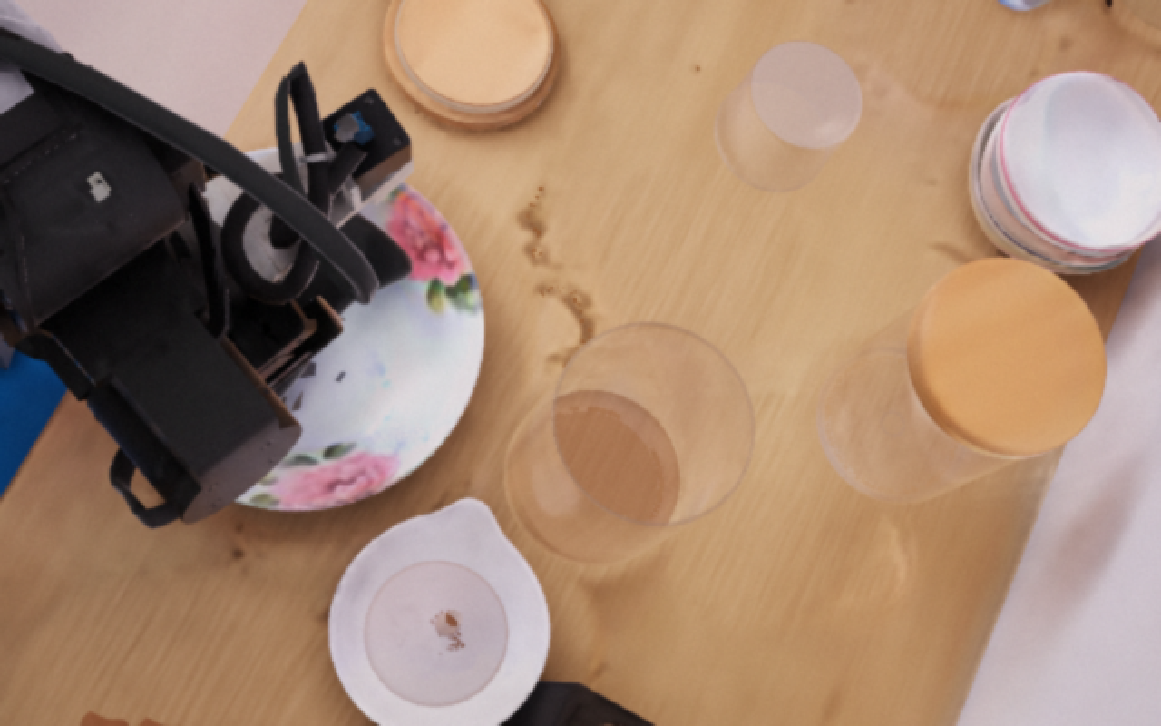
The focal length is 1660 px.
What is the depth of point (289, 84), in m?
0.664
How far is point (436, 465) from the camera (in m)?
0.916
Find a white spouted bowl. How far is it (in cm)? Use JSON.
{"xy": [525, 661], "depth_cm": 87.1}
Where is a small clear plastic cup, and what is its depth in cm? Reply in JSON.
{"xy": [755, 122], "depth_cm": 94.3}
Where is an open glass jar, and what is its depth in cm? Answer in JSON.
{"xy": [650, 472], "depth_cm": 93.7}
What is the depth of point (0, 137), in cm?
53.3
